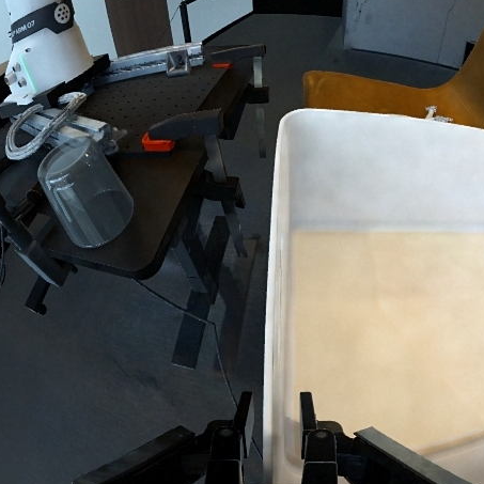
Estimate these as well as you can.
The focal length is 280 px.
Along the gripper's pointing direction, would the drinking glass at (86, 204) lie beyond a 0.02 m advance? Yep.
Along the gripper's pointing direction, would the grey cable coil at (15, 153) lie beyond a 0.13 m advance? Nope.
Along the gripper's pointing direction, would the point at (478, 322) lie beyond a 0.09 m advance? Yep.
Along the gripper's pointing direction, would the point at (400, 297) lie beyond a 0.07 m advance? Yep.
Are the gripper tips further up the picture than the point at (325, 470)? Yep.
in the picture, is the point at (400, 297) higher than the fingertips Yep.
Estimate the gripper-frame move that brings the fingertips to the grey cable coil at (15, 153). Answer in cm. 35.0 cm left; 19.6 cm up; 9.7 cm forward.
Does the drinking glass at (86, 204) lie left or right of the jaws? Left.
